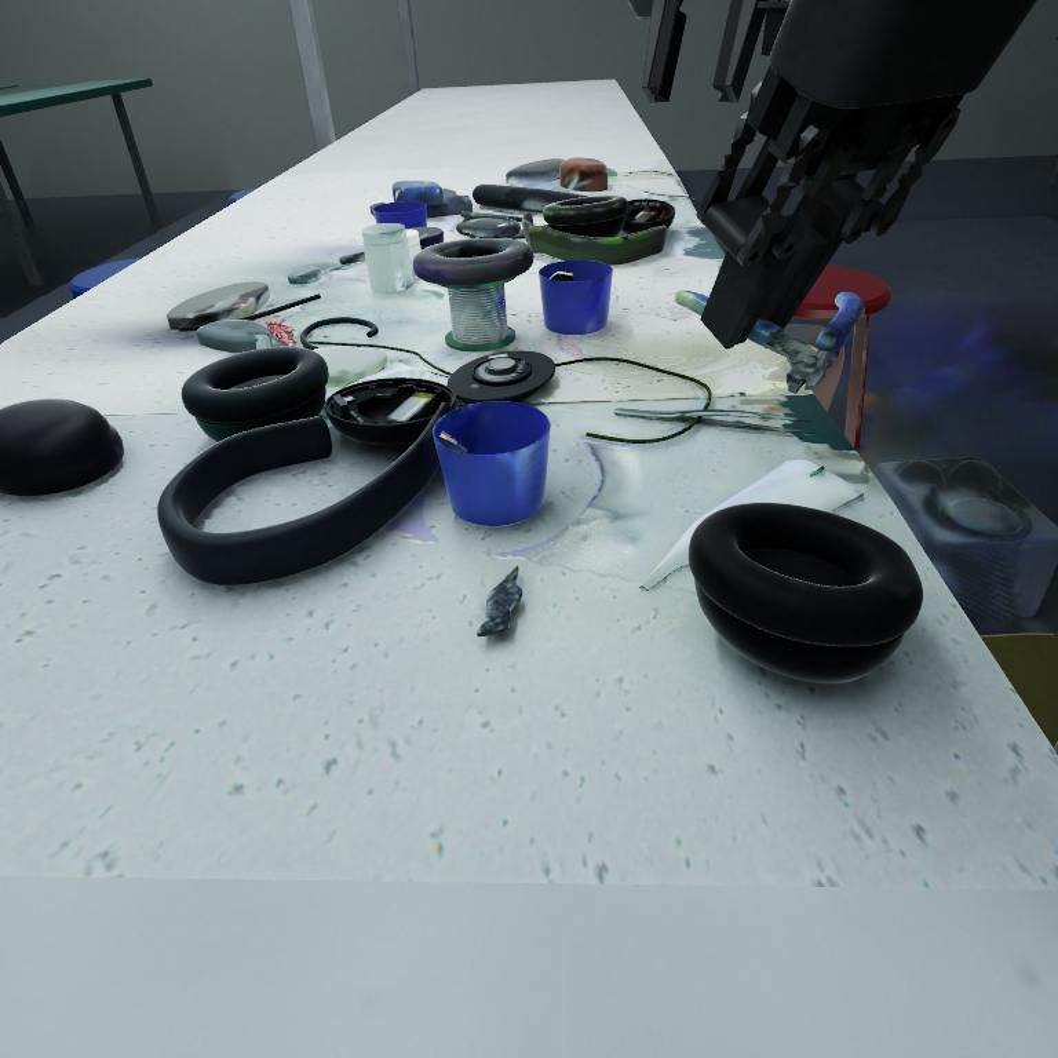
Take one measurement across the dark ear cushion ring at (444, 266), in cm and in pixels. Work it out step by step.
Physical span ≈ 9.8 cm
Edge pixels: (413, 262), (533, 262)
Span in pixels = 533 - 413 = 120 px
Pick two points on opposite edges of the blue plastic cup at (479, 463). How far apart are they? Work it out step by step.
Physical span ≈ 6.0 cm
Edge pixels: (439, 463), (547, 463)
Span in pixels = 547 - 439 = 108 px
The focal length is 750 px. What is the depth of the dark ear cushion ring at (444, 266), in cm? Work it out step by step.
Distance from the camera = focal length × physical span / span in pixels = 750 × 9.8 / 120 = 61.3 cm
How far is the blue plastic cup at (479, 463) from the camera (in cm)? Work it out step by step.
Distance from the camera = focal length × physical span / span in pixels = 750 × 6.0 / 108 = 41.7 cm
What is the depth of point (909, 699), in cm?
30.9
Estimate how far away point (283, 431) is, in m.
0.47
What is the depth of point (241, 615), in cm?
37.2
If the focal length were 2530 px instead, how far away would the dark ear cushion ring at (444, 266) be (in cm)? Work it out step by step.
Distance from the camera = focal length × physical span / span in pixels = 2530 × 9.8 / 120 = 206.6 cm
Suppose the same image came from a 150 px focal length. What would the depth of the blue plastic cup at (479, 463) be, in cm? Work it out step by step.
Distance from the camera = focal length × physical span / span in pixels = 150 × 6.0 / 108 = 8.3 cm
